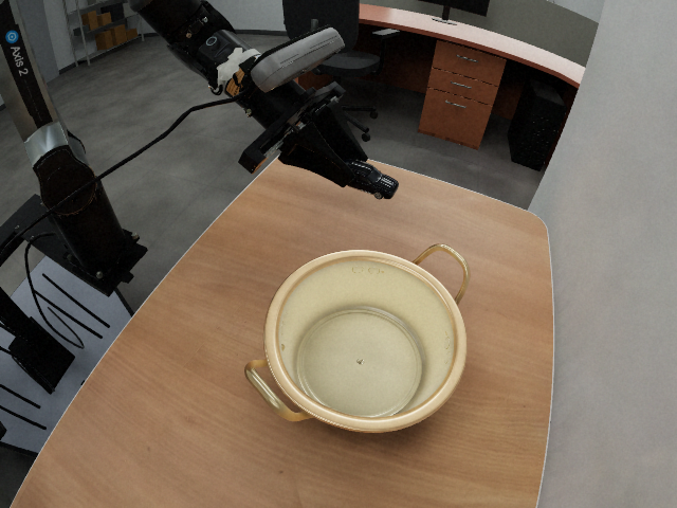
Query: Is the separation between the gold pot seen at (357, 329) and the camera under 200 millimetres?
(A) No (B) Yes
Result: (A) No
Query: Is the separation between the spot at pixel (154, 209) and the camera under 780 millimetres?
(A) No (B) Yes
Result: (A) No
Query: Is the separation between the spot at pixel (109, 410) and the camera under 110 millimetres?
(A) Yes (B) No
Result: (B) No
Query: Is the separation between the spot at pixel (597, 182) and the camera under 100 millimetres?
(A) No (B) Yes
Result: (A) No
